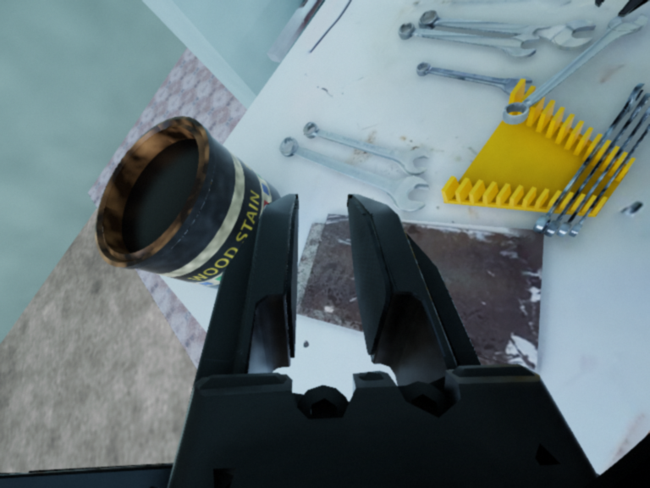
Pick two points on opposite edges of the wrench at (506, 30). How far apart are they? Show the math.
Physical span ≈ 14.9 cm
Edges: (418, 25), (572, 35)
Apparent span = √((572 - 418)² + (35 - 25)²) = 154 px
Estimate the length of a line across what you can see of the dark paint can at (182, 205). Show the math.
Physical span ≈ 13.2 cm
Edges: (139, 269), (223, 145)
Apparent span = √((223 - 139)² + (269 - 145)²) = 150 px
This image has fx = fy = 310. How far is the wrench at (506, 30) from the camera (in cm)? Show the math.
Distance from the camera = focal length × physical span / apparent span = 310 × 14.9 / 154 = 30.0 cm
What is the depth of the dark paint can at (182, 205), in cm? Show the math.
Distance from the camera = focal length × physical span / apparent span = 310 × 13.2 / 150 = 27.3 cm
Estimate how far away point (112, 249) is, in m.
0.28
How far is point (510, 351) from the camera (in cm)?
21.5
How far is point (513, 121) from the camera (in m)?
0.24
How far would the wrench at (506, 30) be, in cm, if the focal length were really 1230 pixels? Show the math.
Distance from the camera = focal length × physical span / apparent span = 1230 × 14.9 / 154 = 119.0 cm
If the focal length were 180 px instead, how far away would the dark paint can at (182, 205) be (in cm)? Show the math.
Distance from the camera = focal length × physical span / apparent span = 180 × 13.2 / 150 = 15.8 cm
